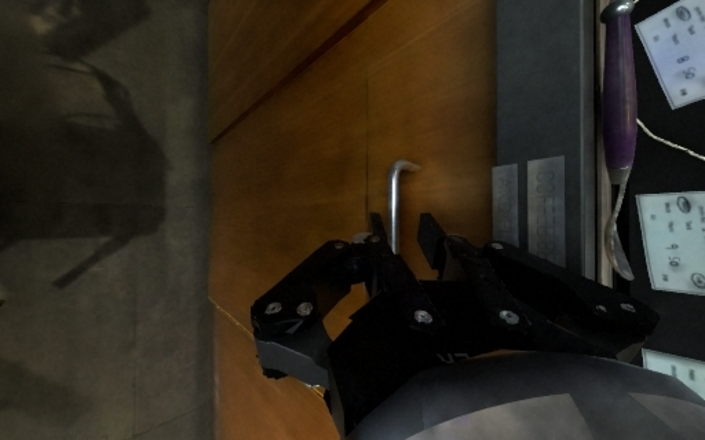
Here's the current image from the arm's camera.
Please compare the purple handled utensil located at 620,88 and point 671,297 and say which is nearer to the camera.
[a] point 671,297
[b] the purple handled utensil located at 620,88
b
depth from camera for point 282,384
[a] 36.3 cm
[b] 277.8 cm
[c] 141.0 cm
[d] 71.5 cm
a
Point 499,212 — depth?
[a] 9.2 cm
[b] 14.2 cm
b
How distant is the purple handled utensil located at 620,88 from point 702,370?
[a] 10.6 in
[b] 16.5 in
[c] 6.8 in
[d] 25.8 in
a
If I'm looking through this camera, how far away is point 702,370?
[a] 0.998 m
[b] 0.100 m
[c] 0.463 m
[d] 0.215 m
d
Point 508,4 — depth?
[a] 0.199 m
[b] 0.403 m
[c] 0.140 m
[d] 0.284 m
c
